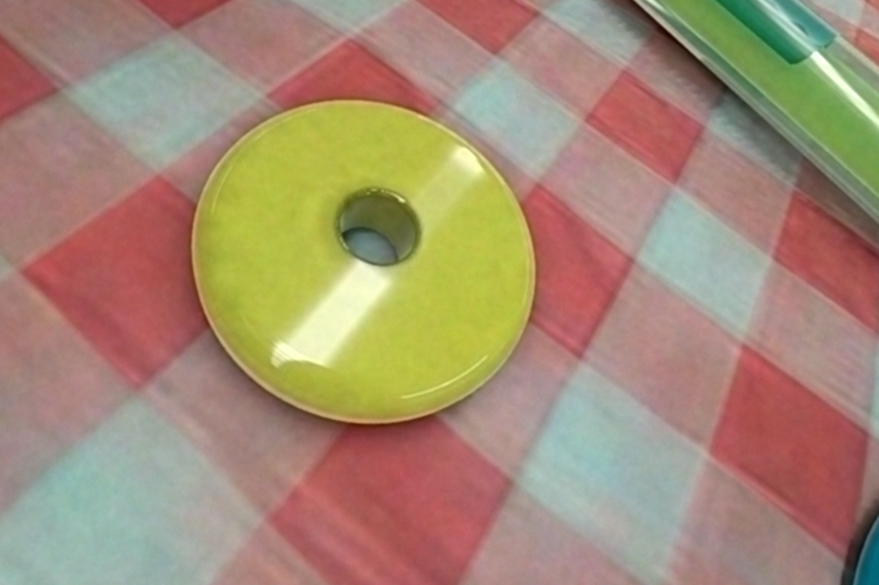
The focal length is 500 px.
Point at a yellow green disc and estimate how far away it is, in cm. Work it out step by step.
Position in the image: (400, 333)
Edges: (192, 261), (534, 261)
Apparent size = 534 - 192 = 342 px
Physical size ≈ 6.3 cm
Distance from the camera = focal length × physical size / apparent size = 500 × 6.3 / 342 = 9.2 cm
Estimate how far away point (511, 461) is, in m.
0.096
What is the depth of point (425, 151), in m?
0.105
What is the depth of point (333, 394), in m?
0.079
